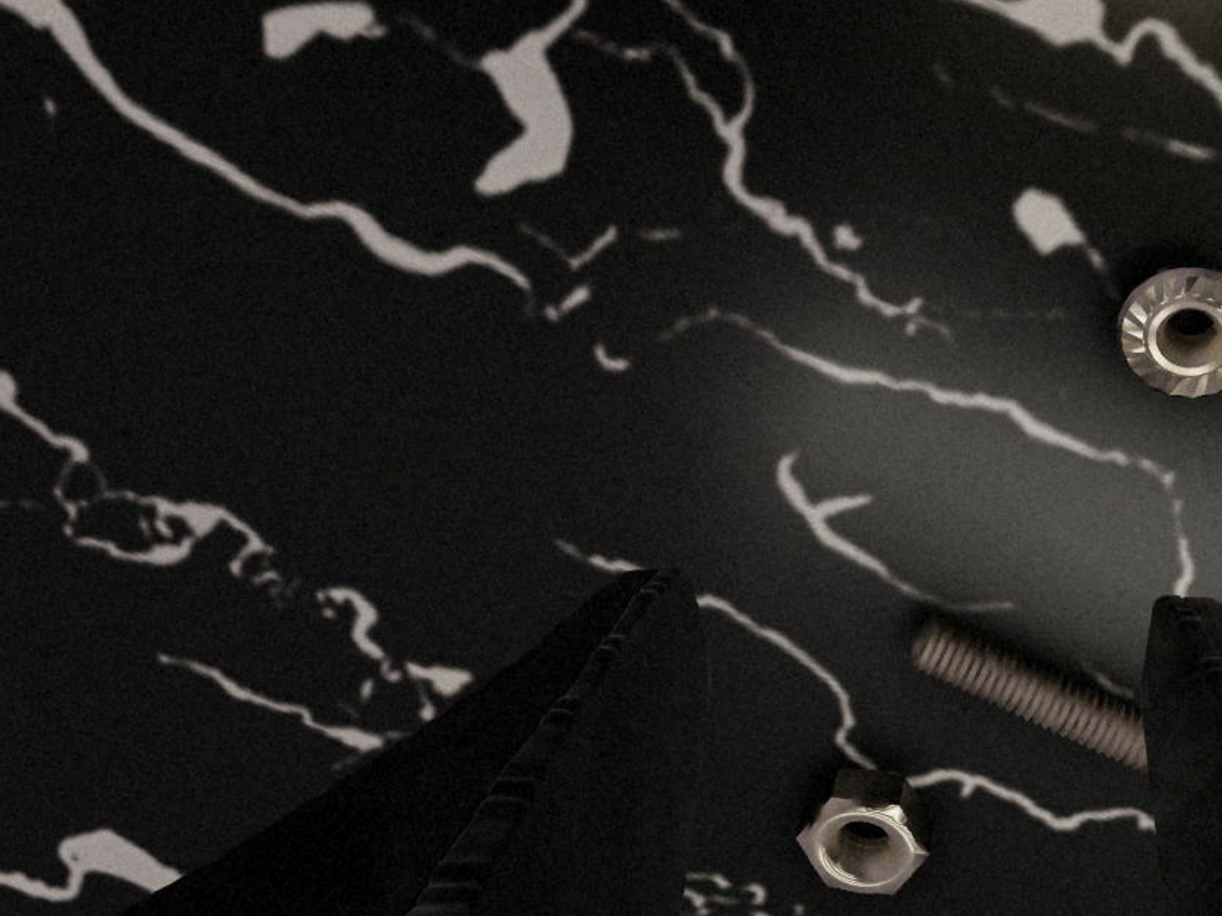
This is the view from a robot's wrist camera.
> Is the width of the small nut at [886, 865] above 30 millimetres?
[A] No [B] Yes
[A]
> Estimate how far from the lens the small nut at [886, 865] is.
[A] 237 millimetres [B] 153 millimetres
[A]
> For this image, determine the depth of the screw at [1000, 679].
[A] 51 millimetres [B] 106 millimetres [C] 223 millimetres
[C]
